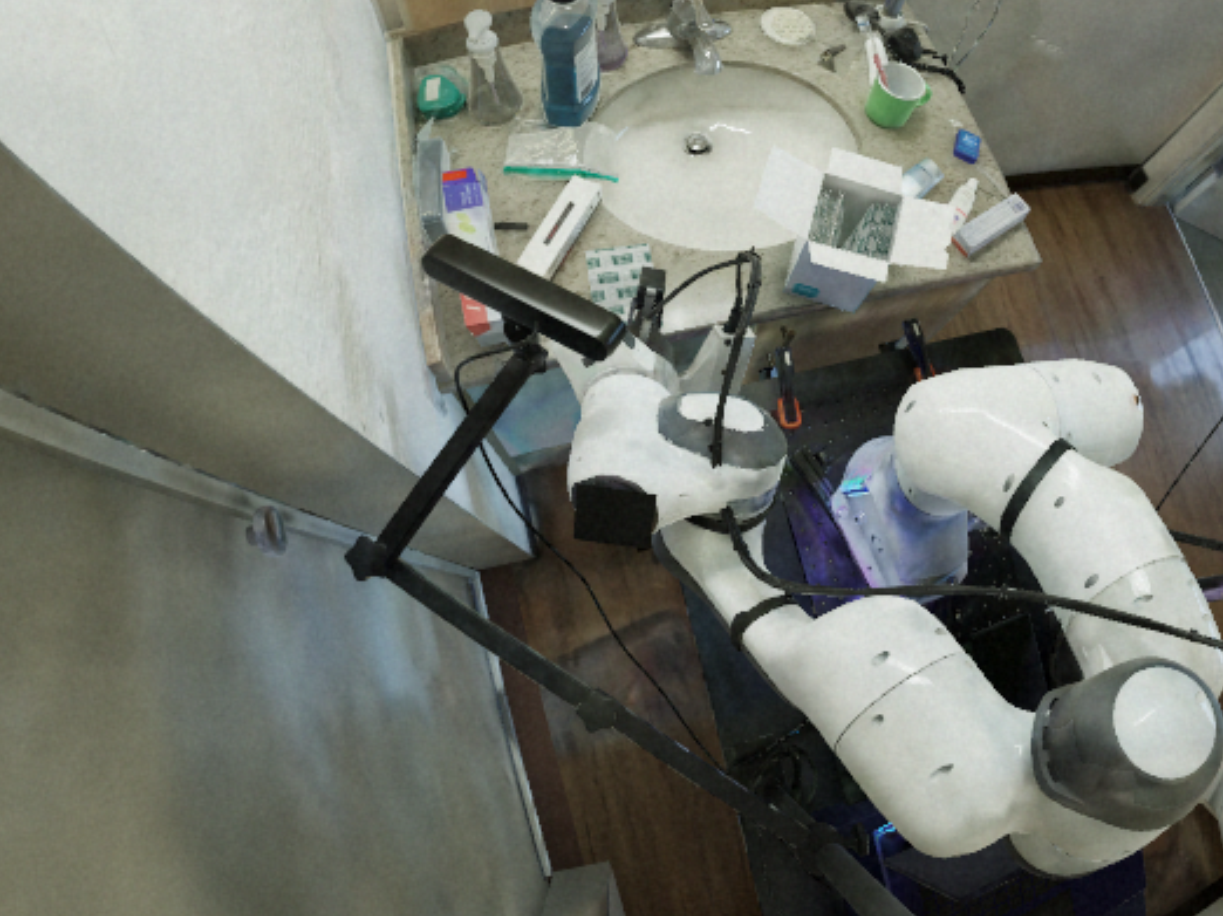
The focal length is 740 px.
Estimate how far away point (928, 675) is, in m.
0.41
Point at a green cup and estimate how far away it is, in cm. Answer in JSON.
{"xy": [877, 104], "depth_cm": 99.0}
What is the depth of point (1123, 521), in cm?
44.8
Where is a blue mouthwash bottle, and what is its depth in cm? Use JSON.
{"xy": [570, 45], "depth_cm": 84.3}
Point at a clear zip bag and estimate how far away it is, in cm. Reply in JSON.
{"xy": [584, 155], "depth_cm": 100.6}
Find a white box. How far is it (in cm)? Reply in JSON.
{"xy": [926, 221], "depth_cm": 80.9}
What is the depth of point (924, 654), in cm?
41.6
